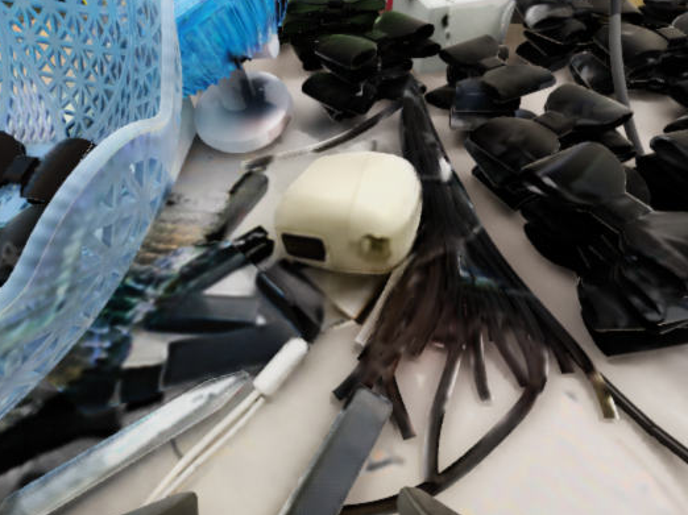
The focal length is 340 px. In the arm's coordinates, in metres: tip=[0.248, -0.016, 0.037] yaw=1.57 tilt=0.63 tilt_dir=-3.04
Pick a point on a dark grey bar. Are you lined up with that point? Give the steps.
Dark grey bar: at (315, 487)
Spot straight below the gripper: (308, 513)
Gap right in the picture ~ 0.002 m
Gap up in the picture ~ 0.006 m
Picture right, in the arm's axes = (cos(yaw), sin(yaw)) = (cos(1.57), sin(1.57)) = (0.001, 1.000)
Picture up, in the arm's axes = (-sin(yaw), cos(yaw)) = (-1.000, 0.001)
Move = gap right * picture right + gap up * picture up = 0.002 * (0.001, 1.000) + 0.006 * (-1.000, 0.001) = (-0.006, 0.002) m
Target = tip + move = (0.248, -0.016) + (-0.006, 0.002) = (0.242, -0.014) m
Length of the move = sqrt((-0.006)**2 + 0.002**2) = 0.006 m
Lined up (within 0.02 m)? 0.006 < 0.02, so yes
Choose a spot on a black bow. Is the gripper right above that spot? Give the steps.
Black bow: at (563, 112)
Spot straight below the gripper: (308, 513)
Gap right in the picture ~ 0.112 m
Gap up in the picture ~ 0.152 m
Picture right, in the arm's axes = (cos(yaw), sin(yaw)) = (cos(1.57), sin(1.57)) = (0.001, 1.000)
Picture up, in the arm's axes = (-sin(yaw), cos(yaw)) = (-1.000, 0.001)
Move = gap right * picture right + gap up * picture up = 0.112 * (0.001, 1.000) + 0.152 * (-1.000, 0.001) = (-0.152, 0.112) m
Target = tip + move = (0.248, -0.016) + (-0.152, 0.112) = (0.096, 0.096) m
Length of the move = sqrt((-0.152)**2 + 0.112**2) = 0.189 m
Lined up (within 0.02 m)? 0.189 >= 0.02, so no
